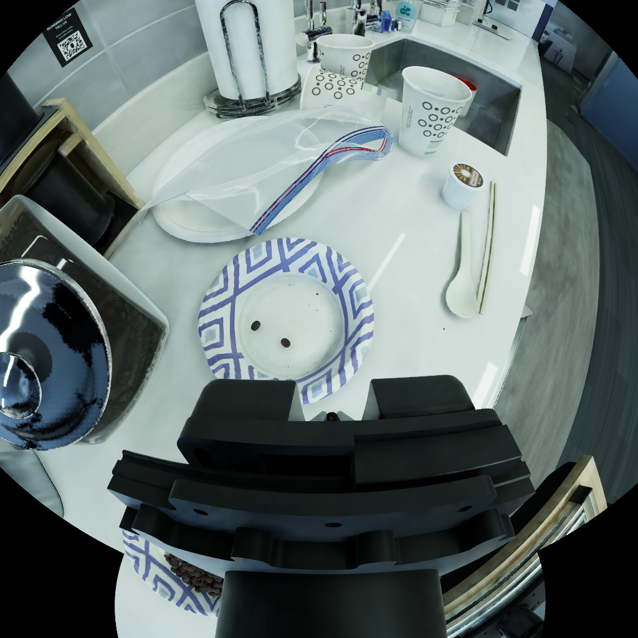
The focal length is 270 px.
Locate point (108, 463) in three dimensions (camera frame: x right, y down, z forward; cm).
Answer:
(-24.0, 16.5, 21.8)

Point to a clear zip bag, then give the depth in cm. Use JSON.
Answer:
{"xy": [284, 147], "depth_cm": 21.7}

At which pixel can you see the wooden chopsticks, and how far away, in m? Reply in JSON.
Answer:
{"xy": [486, 291], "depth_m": 0.265}

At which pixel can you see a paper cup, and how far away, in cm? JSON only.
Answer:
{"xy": [425, 119], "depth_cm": 25.3}

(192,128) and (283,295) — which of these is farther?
(192,128)

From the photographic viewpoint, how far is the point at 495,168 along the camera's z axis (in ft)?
1.065

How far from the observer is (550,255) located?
1247 millimetres

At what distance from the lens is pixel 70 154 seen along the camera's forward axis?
21.3cm

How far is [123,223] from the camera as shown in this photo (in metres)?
0.288

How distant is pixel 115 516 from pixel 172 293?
0.282 meters

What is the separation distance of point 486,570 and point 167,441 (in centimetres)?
52.0

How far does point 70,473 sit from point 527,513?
739 mm

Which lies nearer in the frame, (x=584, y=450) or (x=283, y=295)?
(x=283, y=295)

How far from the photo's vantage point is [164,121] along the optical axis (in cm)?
32.3

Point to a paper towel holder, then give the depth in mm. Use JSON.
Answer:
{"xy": [214, 99], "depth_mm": 345}

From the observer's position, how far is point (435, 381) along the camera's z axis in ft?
0.167

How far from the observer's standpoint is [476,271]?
27.4 centimetres

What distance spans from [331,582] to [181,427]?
0.250 meters

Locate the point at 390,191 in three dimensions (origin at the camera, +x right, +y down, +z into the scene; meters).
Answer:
(0.088, -0.156, 0.305)

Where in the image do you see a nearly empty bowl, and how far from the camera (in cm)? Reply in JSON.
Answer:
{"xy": [304, 276], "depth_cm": 26.7}

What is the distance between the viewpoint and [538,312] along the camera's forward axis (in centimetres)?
114.9

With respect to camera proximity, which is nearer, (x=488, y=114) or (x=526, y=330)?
(x=488, y=114)
